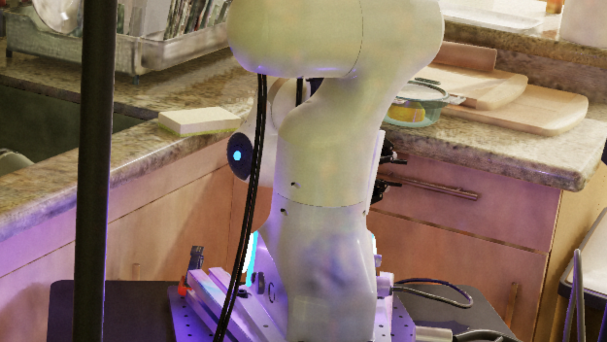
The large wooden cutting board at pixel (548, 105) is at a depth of 2.1 meters.
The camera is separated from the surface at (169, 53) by 1.9 meters.
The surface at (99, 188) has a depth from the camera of 0.9 meters.
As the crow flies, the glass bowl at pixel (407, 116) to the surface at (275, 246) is 0.7 meters.
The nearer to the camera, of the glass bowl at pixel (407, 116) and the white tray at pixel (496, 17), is the glass bowl.
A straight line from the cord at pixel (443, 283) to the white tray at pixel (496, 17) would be 1.0 meters long.
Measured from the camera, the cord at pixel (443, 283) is 1.5 meters away.
